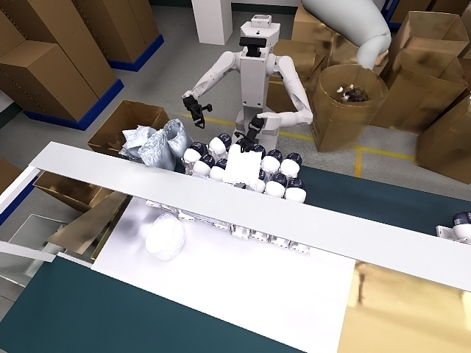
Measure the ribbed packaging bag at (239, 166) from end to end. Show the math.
True span ≈ 20.1 cm
Endpoints: (226, 163), (258, 171)
Span in the image = √((258 − 226)² + (171 − 163)²) = 33 px
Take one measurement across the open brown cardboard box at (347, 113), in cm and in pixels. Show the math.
True span ≈ 64.5 cm
Endpoints: (314, 92), (367, 126)
Span in the image = √((367 − 314)² + (126 − 92)²) = 63 px
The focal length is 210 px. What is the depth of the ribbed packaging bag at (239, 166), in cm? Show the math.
Distance = focal length × true span / span in the image = 210 × 20.1 / 33 = 127.9 cm
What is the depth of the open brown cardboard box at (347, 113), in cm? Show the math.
Distance = focal length × true span / span in the image = 210 × 64.5 / 63 = 215.0 cm
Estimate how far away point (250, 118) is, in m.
2.004
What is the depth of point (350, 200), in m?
1.322
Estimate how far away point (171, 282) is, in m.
1.129
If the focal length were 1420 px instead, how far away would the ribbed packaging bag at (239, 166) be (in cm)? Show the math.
Distance = focal length × true span / span in the image = 1420 × 20.1 / 33 = 864.9 cm
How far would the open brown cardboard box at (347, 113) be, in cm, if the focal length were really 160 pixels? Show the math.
Distance = focal length × true span / span in the image = 160 × 64.5 / 63 = 163.8 cm
